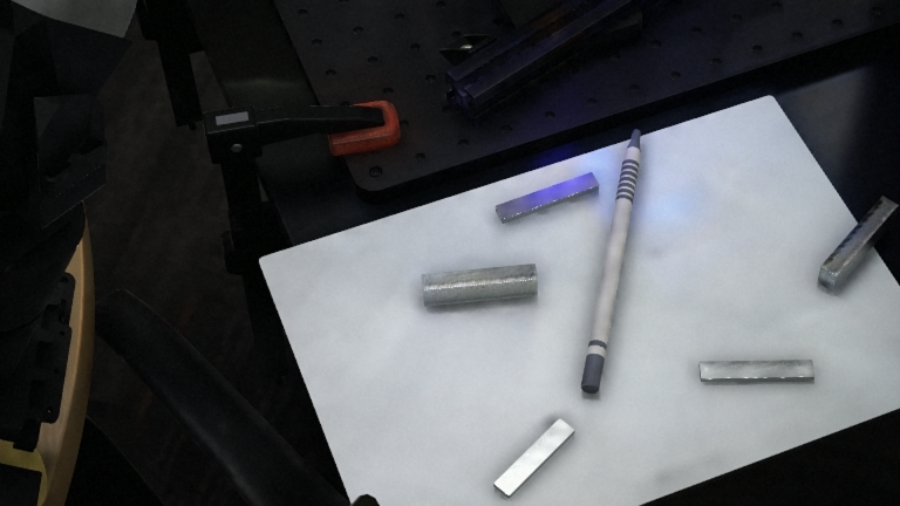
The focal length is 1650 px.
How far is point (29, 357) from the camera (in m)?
0.723
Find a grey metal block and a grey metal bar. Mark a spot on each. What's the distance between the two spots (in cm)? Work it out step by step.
Grey metal block: pixel (864, 231), depth ~ 84.4 cm
Grey metal bar: pixel (574, 185), depth ~ 88.0 cm
Difference in the image plane ~ 14.8 cm
Depth difference = 88.0 - 84.4 = 3.6 cm
Total distance = sqrt(difference in the image plane**2 + depth difference**2) = sqrt(14.8**2 + 3.6**2) = 15.2 cm
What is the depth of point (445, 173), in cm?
89.0
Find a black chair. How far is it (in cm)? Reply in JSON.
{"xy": [227, 423], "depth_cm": 95.7}
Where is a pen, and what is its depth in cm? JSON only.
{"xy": [611, 258], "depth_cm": 84.6}
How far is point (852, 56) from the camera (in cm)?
94.1
